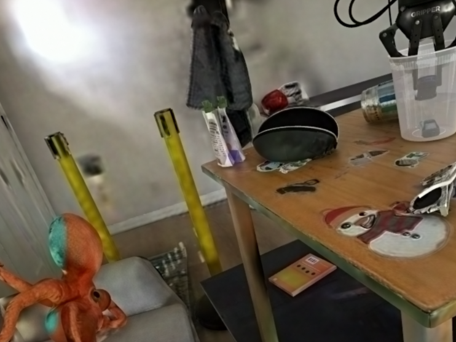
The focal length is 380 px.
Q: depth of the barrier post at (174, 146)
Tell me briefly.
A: Approximately 154.8 cm.
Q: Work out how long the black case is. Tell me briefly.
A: Around 15.8 cm long.
